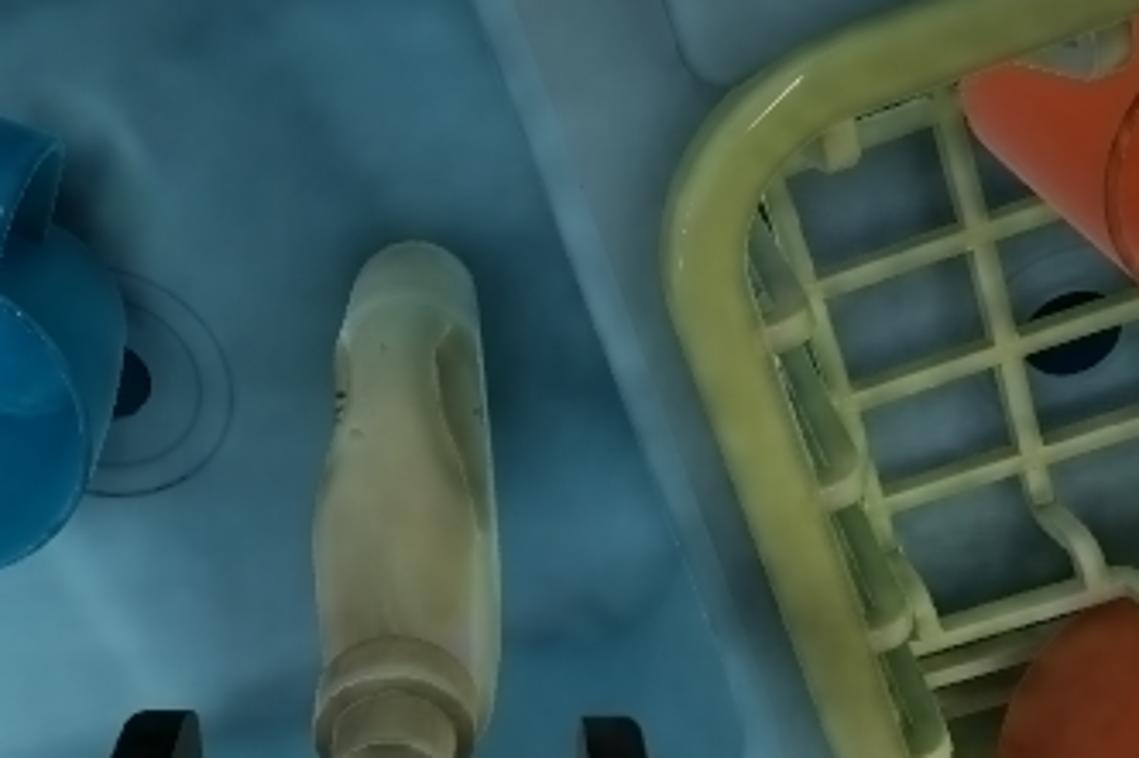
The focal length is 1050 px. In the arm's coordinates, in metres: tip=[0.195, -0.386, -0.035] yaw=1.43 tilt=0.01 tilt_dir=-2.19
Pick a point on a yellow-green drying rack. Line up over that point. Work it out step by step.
Yellow-green drying rack: pixel (766, 138)
Where the gripper would land: (392, 706)
Gap right in the image ≈ 0.042 m
Gap up in the image ≈ 0.070 m
Image right, in the arm's axes = (cos(yaw), sin(yaw)) = (cos(1.43), sin(1.43)) = (0.140, 0.990)
Image up, in the arm's axes = (-sin(yaw), cos(yaw)) = (-0.990, 0.140)
Move = gap right × image right + gap up × image up = 0.042 × (0.140, 0.990) + 0.070 × (-0.990, 0.140) = (-0.063, 0.051) m
New position = tip + move = (0.195, -0.386) + (-0.063, 0.051) = (0.132, -0.335) m
Length of the move = √((-0.063)² + 0.051²) = 0.081 m
Lined up already (within 0.02 m)? 0.081 ≥ 0.02, so no
